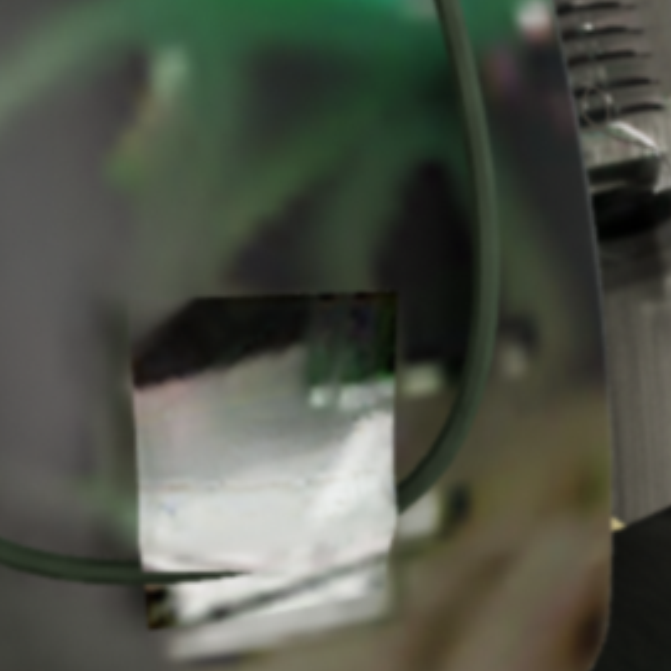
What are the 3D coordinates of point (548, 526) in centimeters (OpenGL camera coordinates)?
(3.8, -3.3, -12.4)

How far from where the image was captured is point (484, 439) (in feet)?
0.394

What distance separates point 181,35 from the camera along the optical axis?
0.344ft

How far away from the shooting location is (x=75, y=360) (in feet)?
0.352

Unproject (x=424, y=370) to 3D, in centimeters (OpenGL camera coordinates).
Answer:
(1.4, -0.6, -11.7)

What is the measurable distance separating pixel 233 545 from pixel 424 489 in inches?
1.21

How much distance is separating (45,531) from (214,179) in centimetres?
6.2

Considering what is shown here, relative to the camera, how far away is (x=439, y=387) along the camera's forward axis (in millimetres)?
118

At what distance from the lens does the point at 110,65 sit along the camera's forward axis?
0.103 metres

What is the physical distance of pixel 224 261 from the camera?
0.360ft

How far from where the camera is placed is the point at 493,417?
12.0 centimetres

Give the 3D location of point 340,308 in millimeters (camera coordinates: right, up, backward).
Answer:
(1, 4, -109)

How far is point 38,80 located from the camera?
10.2 centimetres

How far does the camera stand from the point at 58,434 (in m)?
0.108
